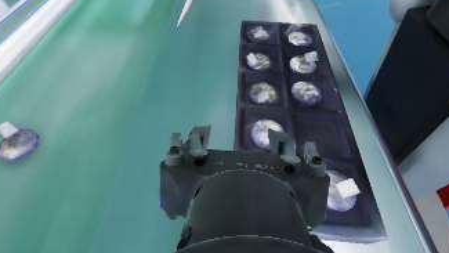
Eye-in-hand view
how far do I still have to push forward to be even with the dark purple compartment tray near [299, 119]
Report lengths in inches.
It's 2.5 in.

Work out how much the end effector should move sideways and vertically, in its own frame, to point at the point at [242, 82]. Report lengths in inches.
Move 0.2 in right and 1.7 in up.

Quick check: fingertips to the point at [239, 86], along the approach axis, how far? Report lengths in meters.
That'd be 0.080 m.

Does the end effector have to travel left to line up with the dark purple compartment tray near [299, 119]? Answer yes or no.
no

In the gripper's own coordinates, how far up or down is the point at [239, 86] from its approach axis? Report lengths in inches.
The gripper should go 1.5 in up.

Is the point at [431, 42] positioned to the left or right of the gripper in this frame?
Pretty sure it's right.

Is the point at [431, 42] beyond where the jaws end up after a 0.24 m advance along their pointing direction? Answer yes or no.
no

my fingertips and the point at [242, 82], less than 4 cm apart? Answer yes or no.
no

